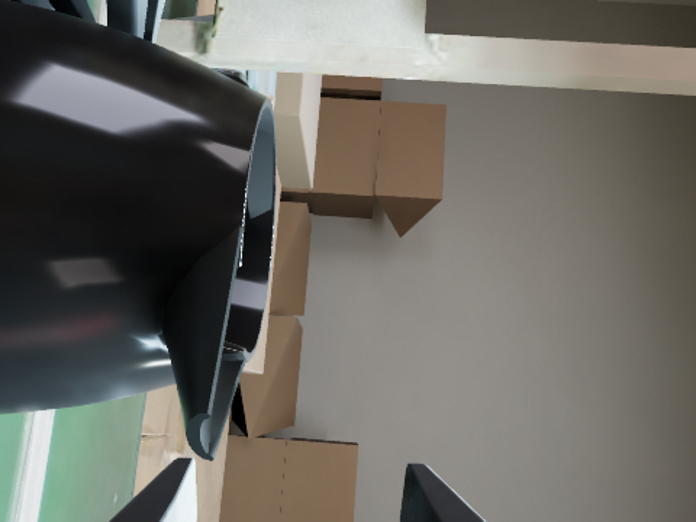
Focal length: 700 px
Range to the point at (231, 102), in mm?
175 mm
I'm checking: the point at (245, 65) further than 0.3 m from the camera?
yes
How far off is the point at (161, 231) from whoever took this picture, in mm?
156 mm
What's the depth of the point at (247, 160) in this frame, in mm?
166 mm
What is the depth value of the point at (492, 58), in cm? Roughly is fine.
74 cm
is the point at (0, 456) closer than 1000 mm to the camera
yes
